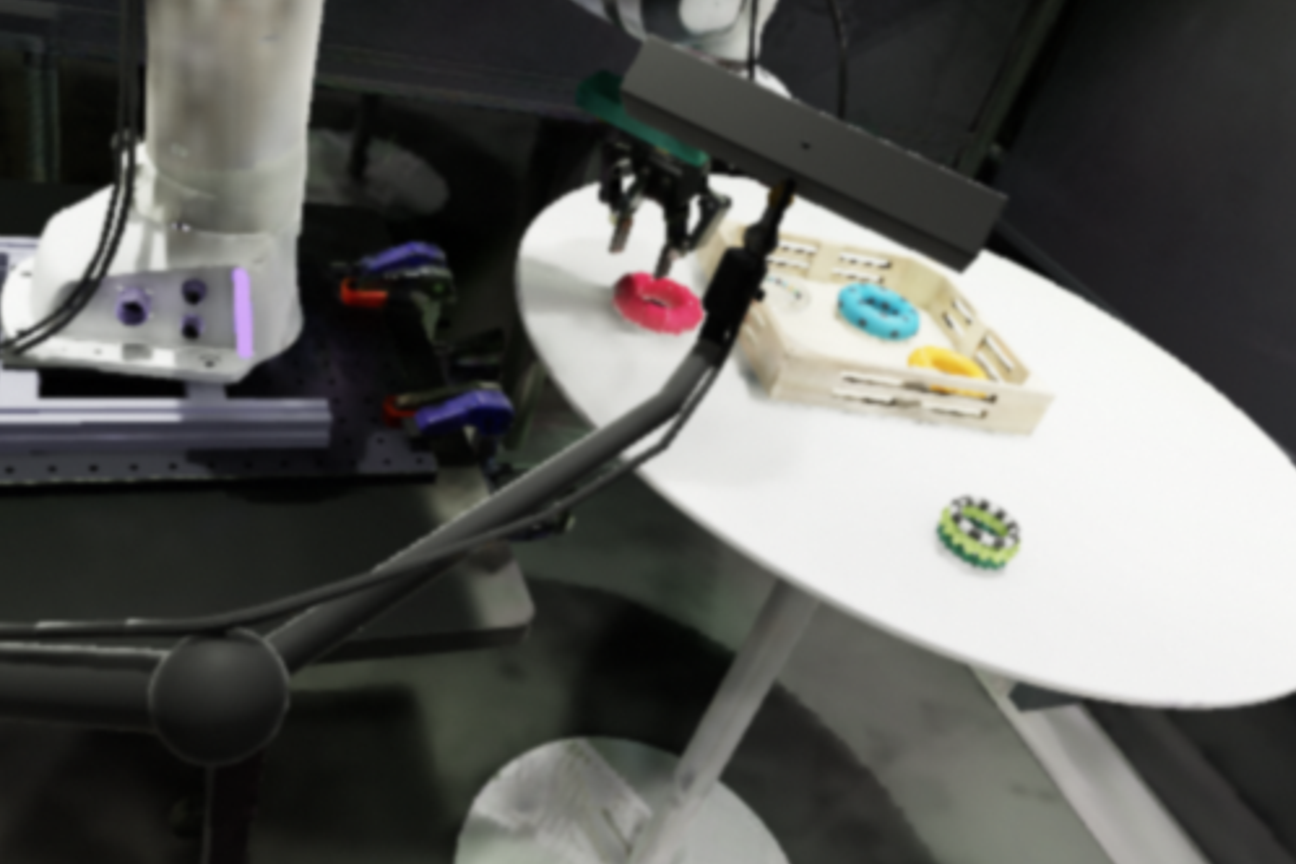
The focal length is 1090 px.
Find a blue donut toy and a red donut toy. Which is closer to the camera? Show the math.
Blue donut toy: at (888, 308), depth ~ 124.2 cm
Red donut toy: at (680, 321), depth ~ 106.4 cm
Depths: 106.4 < 124.2
Closer to the camera: red donut toy
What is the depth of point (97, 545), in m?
0.704
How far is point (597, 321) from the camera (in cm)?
106.2
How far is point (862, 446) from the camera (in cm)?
100.7
